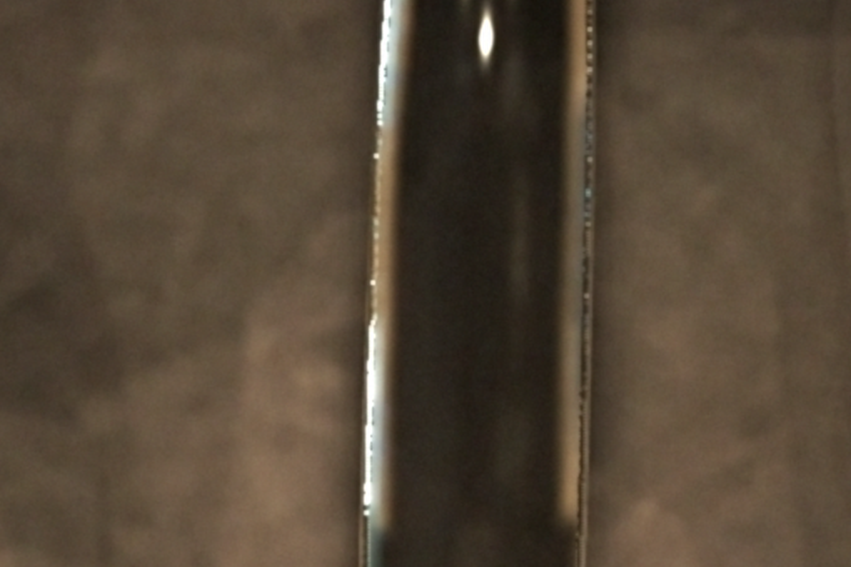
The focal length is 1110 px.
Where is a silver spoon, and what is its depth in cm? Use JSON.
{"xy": [429, 506], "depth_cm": 7.7}
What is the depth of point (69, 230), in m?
0.08
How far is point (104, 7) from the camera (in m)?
0.08
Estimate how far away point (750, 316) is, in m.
0.08
